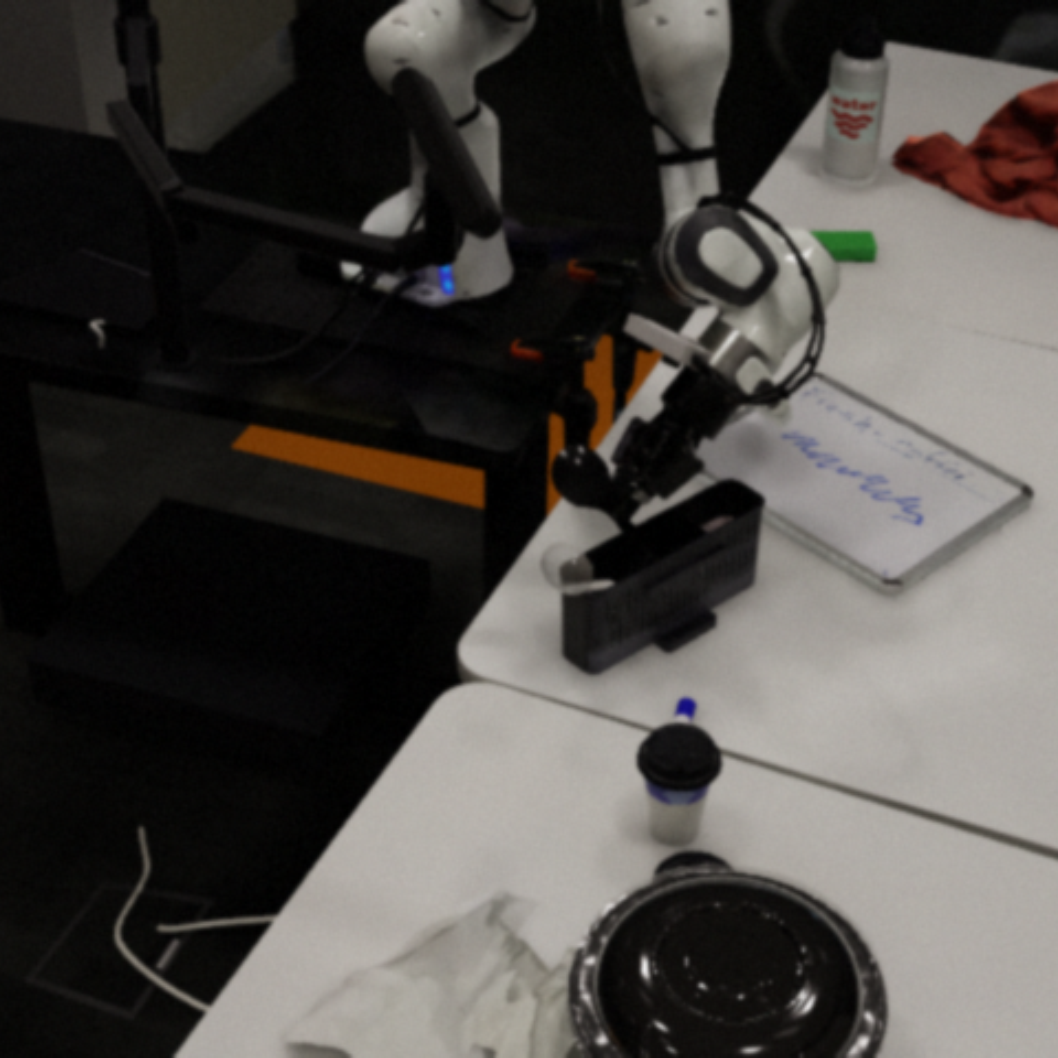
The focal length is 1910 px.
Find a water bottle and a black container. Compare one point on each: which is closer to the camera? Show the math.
Water bottle: pixel (851, 78), depth ~ 283.3 cm
Black container: pixel (699, 578), depth ~ 206.4 cm
Compare the depths: 206.4 < 283.3
Closer to the camera: black container
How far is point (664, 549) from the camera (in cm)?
209.4
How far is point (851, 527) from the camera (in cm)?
222.6
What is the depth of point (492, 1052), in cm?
163.5
